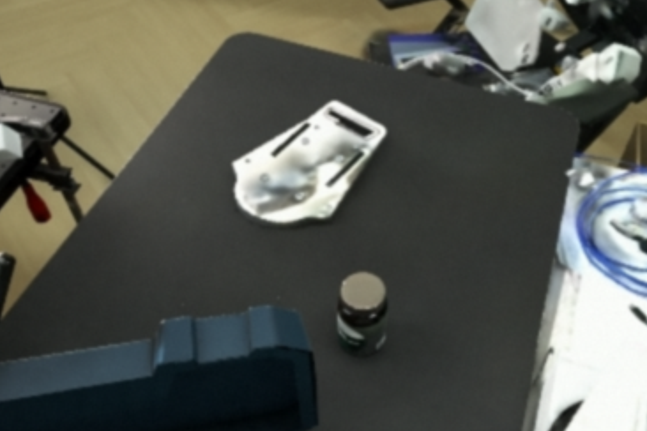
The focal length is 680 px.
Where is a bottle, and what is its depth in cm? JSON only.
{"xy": [373, 327], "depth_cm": 85.0}
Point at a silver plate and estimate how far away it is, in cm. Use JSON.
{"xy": [271, 173], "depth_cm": 107.1}
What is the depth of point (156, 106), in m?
2.230
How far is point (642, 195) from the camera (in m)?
1.177
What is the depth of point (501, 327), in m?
0.954
